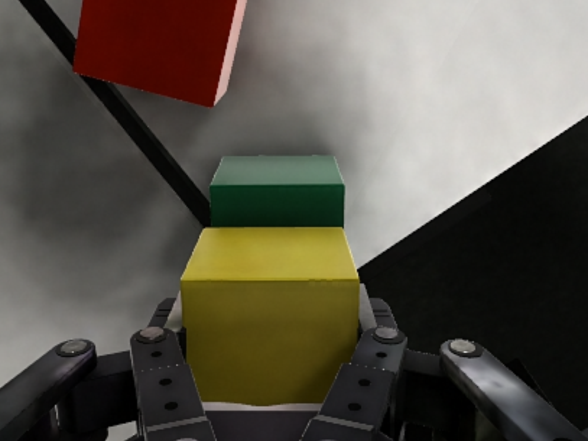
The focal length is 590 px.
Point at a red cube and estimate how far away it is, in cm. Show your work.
Position in the image: (175, 54)
Opposite edges: (82, 0), (238, 35)
Size in the image = sqrt((238 - 82)^2 + (35 - 0)^2) = 160 px
Actual size ≈ 5.4 cm
Distance = focal length * actual size / size in the image = 590 * 5.4 / 160 = 19.9 cm
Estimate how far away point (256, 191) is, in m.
0.215
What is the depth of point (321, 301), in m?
0.163
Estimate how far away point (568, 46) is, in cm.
24.8
